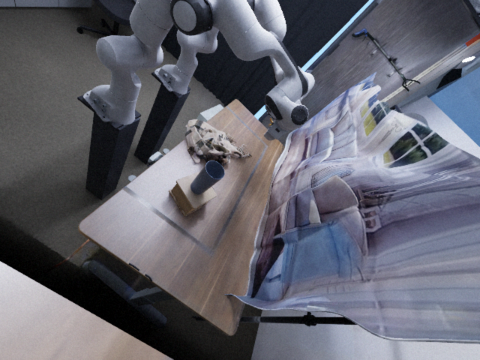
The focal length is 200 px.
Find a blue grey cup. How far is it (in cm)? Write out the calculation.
Location: (217, 172)
Opposite edges: (192, 192), (220, 164)
Apparent size = √((220 - 192)² + (192 - 164)²) = 40 px
Real size ≈ 18.0 cm
Depth = focal length · real size / apparent size = 200 · 18.0 / 40 = 90.0 cm
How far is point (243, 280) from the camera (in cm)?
96.0
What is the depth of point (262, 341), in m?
1.67
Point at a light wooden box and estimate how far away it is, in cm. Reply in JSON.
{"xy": [185, 194], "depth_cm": 86.6}
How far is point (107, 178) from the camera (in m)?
1.29
